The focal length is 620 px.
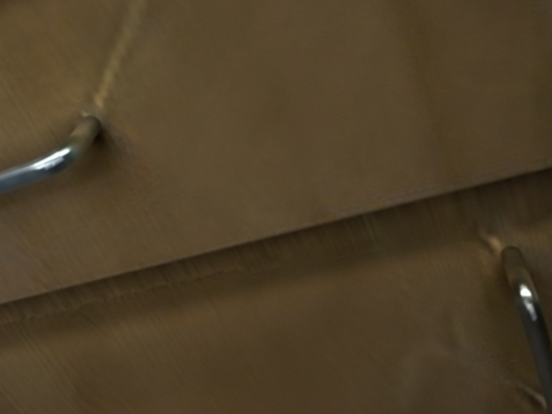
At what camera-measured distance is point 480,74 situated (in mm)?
220

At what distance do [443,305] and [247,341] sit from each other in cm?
9.7

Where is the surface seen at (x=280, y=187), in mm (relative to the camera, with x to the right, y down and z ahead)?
(1, -8, 255)

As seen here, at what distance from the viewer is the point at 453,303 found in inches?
11.54

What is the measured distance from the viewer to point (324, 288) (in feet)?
0.971

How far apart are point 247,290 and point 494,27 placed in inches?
6.32

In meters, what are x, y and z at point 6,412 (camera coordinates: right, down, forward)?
(-0.169, 0.128, 0.385)

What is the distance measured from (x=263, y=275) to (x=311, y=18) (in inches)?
5.07

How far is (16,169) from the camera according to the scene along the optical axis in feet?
0.738

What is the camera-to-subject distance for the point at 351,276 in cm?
29.0

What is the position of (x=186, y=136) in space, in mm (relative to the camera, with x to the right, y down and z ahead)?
(-36, -28, 245)

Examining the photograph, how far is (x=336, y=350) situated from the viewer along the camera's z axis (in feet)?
1.048

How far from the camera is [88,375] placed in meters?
0.354

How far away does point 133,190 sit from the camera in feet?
0.864

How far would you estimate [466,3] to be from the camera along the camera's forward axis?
206mm
